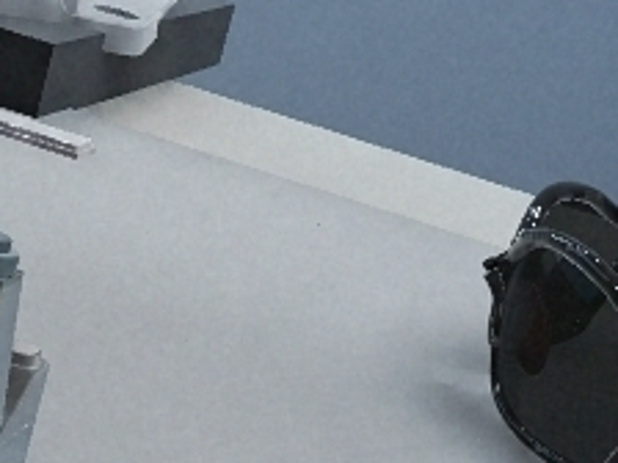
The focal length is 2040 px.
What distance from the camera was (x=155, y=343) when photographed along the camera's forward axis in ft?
1.394

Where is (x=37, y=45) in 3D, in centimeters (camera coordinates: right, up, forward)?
(-8.0, 5.5, 60.0)

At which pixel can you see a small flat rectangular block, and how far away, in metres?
(56, 141), 0.569 metres

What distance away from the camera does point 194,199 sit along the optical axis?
55.9 cm

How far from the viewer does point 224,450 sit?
14.73 inches

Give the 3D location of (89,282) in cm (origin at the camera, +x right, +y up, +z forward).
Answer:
(-4.9, -1.1, 45.4)

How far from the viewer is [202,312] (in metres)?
0.456

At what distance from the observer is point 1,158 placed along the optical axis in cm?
54.4

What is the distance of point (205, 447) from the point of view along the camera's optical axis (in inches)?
14.67

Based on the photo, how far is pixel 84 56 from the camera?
630 millimetres

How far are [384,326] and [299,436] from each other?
98 mm

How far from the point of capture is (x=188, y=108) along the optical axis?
0.704 m
